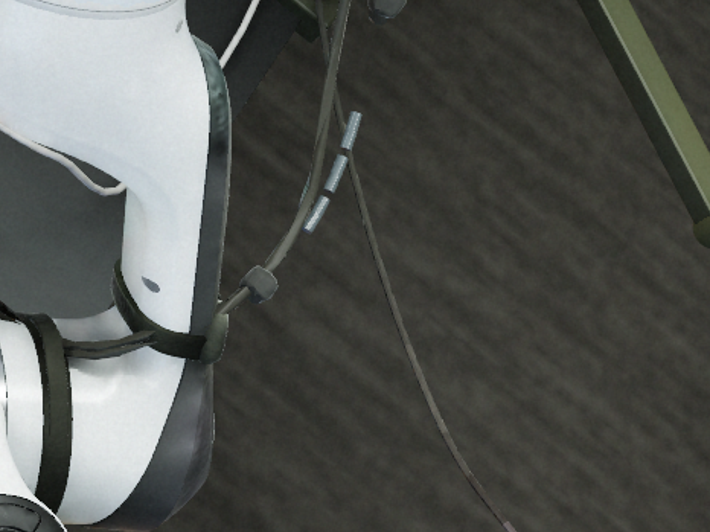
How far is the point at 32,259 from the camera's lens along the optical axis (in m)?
2.12

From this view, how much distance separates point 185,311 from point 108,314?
0.217 feet

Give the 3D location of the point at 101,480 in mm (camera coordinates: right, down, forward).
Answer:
(-117, 99, 1584)

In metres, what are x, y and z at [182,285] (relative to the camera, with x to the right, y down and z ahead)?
(-0.078, 0.009, 1.551)

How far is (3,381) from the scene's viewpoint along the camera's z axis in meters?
1.56

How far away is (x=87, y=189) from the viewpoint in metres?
2.15

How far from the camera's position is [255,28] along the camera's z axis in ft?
7.33

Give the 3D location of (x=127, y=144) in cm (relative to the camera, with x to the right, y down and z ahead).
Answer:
(-9.8, -5.2, 147.8)

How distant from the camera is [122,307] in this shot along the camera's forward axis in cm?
158.1

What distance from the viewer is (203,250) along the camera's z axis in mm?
1543

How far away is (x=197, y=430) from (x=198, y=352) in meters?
0.04

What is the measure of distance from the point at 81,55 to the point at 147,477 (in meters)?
0.25

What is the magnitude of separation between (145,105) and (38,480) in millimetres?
204

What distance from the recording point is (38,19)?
141.6cm

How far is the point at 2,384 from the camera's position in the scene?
1.56 m

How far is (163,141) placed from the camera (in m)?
1.49
